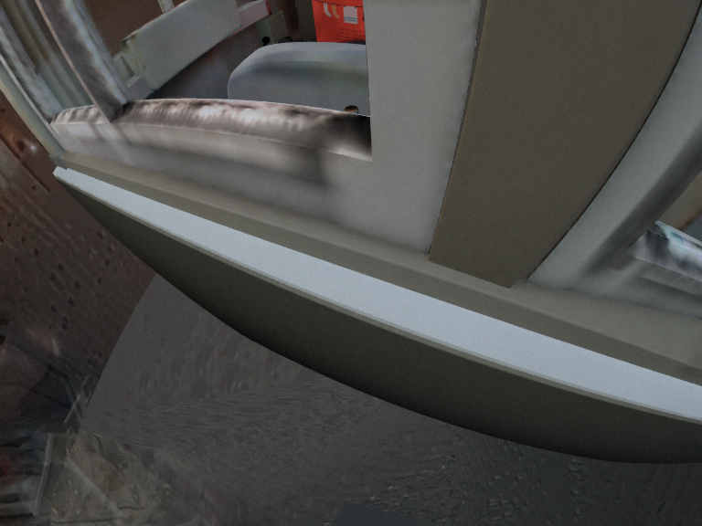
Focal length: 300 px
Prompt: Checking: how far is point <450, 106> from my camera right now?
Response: The camera depth at point <450, 106> is 9cm.

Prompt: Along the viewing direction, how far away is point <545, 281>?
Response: Relative to the camera, point <545, 281> sits at a depth of 16cm.

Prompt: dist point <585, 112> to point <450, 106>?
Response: In the real scene, point <585, 112> and point <450, 106> are separated by 5cm, point to point.

